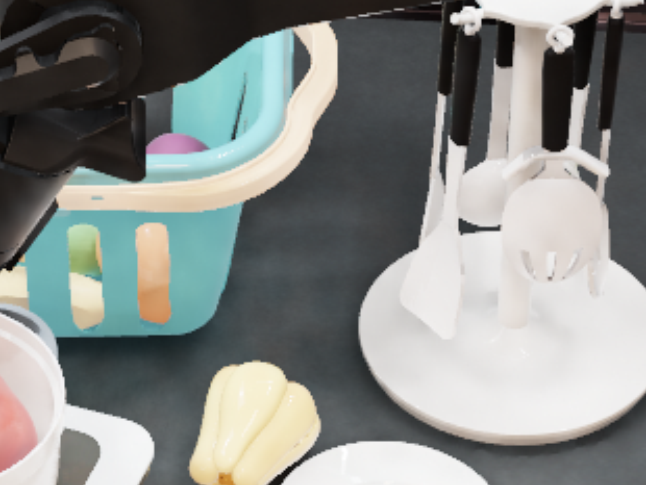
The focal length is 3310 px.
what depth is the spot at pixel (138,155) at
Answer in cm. 112 centimetres
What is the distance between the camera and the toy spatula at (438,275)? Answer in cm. 144 centimetres
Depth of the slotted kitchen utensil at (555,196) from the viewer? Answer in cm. 140 centimetres
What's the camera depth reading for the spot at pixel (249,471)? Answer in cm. 139 centimetres
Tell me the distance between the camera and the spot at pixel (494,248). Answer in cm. 154 centimetres
